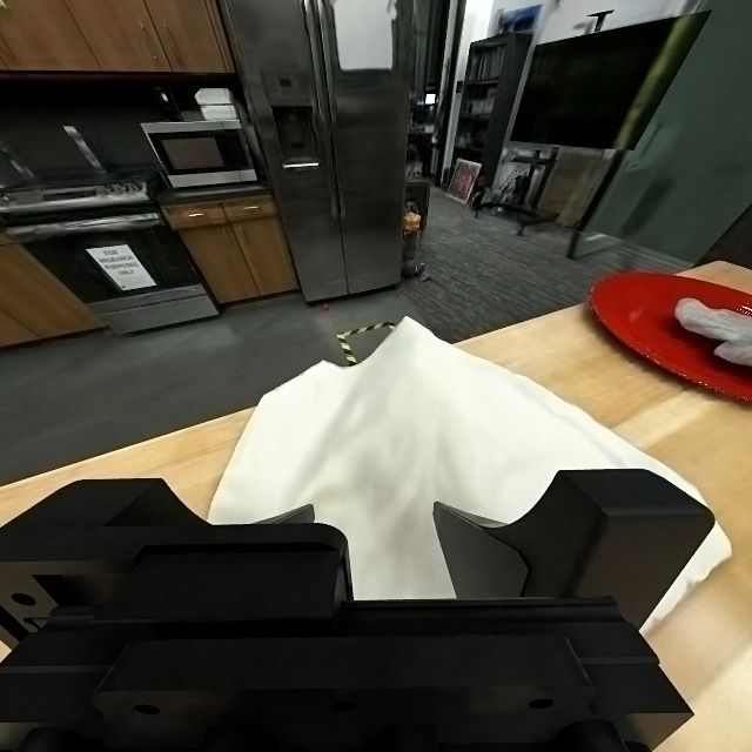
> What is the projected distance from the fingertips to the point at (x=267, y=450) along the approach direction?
Projected onto the approach axis, the distance from the fingertips to the point at (x=267, y=450) comes to 0.076 m.
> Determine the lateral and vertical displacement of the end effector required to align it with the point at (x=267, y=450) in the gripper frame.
The alignment correction needed for the point at (x=267, y=450) in gripper coordinates is 0.101 m left and 0.018 m down.
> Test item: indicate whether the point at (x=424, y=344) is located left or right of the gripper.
Horizontally, the point at (x=424, y=344) is offset from the gripper to the right.
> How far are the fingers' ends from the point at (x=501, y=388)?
The distance separating the point at (x=501, y=388) from the fingertips is 0.144 m.
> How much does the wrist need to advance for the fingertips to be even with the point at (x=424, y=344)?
The gripper's remaining advance to be level with the point at (x=424, y=344) is 0.111 m.
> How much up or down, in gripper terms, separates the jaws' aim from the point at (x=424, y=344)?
The vertical component of the point at (x=424, y=344)'s offset from the gripper axis, in the wrist image, is 0.075 m up.
